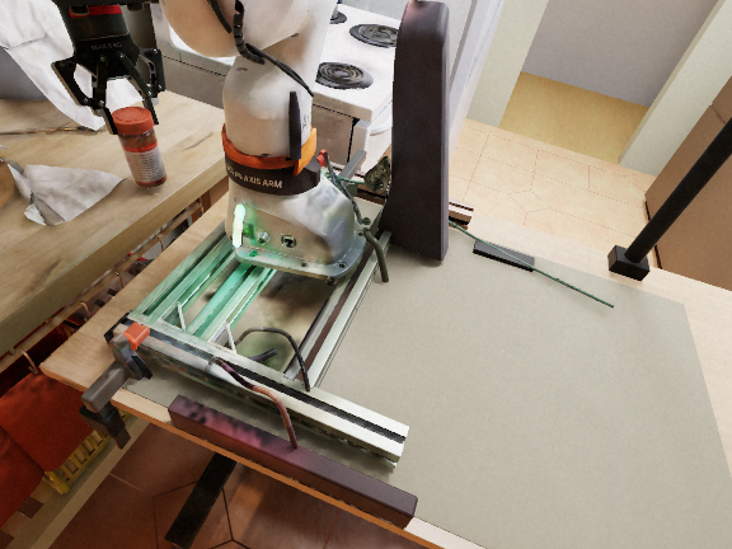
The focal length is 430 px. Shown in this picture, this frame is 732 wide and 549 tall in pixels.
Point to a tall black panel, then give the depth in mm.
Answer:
[421, 197], 679 mm

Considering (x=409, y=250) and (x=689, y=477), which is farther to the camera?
(x=409, y=250)

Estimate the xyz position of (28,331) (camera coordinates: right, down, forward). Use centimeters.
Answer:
(-43.1, 7.2, 54.6)

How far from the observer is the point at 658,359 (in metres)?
0.67

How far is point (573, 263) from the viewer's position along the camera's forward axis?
0.81 meters

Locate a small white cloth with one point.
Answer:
[55, 188]

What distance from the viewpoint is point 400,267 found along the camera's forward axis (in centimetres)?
73.6

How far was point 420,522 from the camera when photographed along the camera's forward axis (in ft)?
1.53

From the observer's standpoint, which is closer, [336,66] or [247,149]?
[247,149]

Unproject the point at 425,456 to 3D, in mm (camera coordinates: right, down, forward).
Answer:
(70, 215, 516)

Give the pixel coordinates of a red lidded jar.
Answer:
(150, 172)

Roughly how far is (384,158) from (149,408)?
47.0cm

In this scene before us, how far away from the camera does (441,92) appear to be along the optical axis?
0.57 metres

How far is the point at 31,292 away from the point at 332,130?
2.547ft

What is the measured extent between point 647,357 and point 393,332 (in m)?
0.40

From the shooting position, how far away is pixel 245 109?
497mm

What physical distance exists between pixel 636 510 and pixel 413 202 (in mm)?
488

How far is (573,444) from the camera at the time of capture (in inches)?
21.80

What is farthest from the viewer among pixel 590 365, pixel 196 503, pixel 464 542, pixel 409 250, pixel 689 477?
pixel 196 503

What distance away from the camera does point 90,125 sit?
0.78 m
